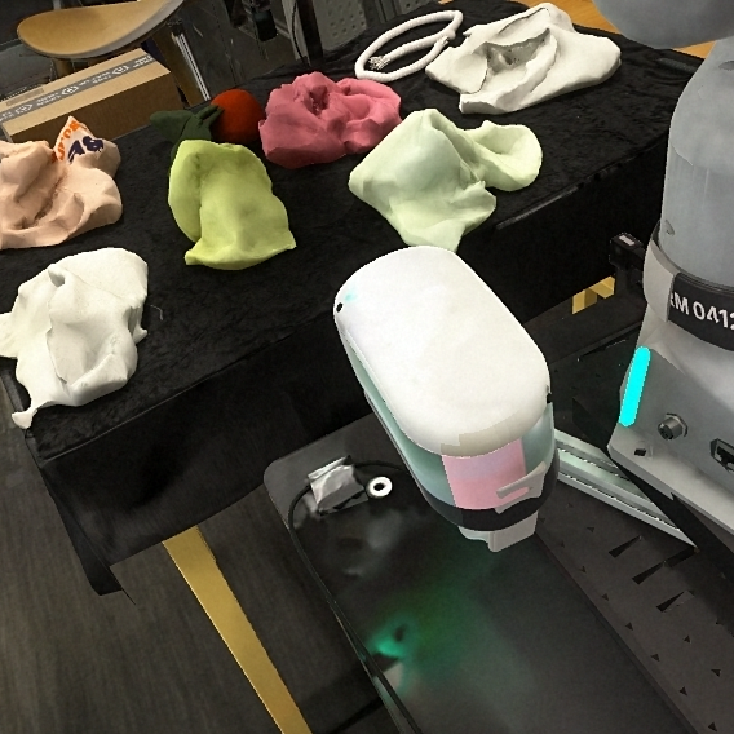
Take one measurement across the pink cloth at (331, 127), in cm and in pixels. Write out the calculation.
Actual size ≈ 11.3 cm
Edges: (322, 73), (337, 158)
Size in pixels = √((337 - 322)² + (158 - 73)²) = 86 px
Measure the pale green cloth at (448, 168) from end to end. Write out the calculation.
Actual size ≈ 13.5 cm
Edges: (402, 122), (492, 212)
Size in pixels = √((492 - 402)² + (212 - 122)²) = 127 px
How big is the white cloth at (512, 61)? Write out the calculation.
Actual size ≈ 19.0 cm
Edges: (444, 84), (593, 36)
Size in pixels = √((593 - 444)² + (84 - 36)²) = 157 px
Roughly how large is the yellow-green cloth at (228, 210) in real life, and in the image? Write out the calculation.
Actual size ≈ 14.1 cm
Edges: (208, 141), (245, 268)
Size in pixels = √((245 - 208)² + (268 - 141)²) = 132 px
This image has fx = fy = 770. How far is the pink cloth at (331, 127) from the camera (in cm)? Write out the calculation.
Depth = focal length × actual size / size in pixels = 770 × 11.3 / 86 = 101.2 cm
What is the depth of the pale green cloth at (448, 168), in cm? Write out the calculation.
Depth = focal length × actual size / size in pixels = 770 × 13.5 / 127 = 81.9 cm
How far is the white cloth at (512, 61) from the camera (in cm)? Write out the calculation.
Depth = focal length × actual size / size in pixels = 770 × 19.0 / 157 = 93.2 cm
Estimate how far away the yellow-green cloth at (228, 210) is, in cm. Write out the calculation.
Depth = focal length × actual size / size in pixels = 770 × 14.1 / 132 = 82.2 cm
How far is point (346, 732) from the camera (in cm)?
136.5
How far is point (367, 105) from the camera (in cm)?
97.5
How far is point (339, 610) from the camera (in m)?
0.56
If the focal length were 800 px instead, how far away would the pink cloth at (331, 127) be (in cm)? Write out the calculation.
Depth = focal length × actual size / size in pixels = 800 × 11.3 / 86 = 105.1 cm
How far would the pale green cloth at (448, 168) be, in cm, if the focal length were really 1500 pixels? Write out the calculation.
Depth = focal length × actual size / size in pixels = 1500 × 13.5 / 127 = 159.4 cm
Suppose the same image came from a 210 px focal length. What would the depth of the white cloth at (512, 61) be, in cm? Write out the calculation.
Depth = focal length × actual size / size in pixels = 210 × 19.0 / 157 = 25.4 cm
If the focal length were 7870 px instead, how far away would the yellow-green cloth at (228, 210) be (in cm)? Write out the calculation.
Depth = focal length × actual size / size in pixels = 7870 × 14.1 / 132 = 840.7 cm
